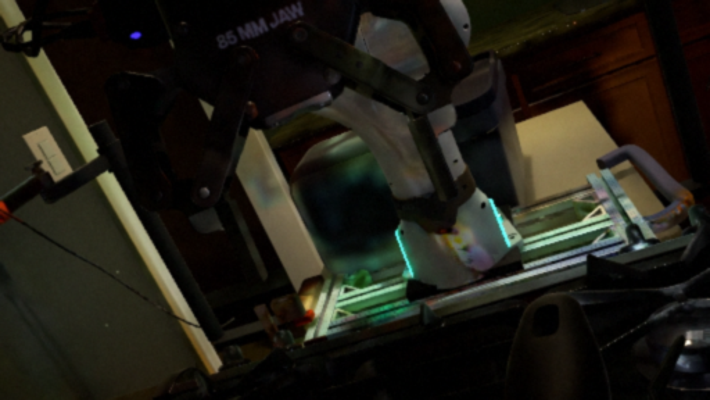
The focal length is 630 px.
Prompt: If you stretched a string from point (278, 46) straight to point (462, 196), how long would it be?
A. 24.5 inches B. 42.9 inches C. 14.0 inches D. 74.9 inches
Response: A

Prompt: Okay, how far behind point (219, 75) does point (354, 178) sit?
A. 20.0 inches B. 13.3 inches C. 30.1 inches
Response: C

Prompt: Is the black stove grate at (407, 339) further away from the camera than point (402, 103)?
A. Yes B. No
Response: A

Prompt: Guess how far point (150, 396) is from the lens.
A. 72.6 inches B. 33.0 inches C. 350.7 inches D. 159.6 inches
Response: B

